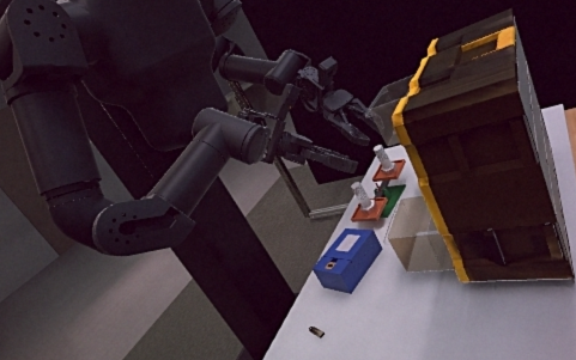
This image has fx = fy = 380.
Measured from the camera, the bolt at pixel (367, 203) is 35 in away.
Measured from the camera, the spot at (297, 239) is 91 in away.
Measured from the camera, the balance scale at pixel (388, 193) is 37 in away.
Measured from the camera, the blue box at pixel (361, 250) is 30 in away.
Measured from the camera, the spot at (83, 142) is 22 in away.
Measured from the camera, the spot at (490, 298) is 23 in away.
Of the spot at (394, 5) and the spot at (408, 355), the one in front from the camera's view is the spot at (408, 355).
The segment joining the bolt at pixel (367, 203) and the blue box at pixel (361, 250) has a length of 6 in.
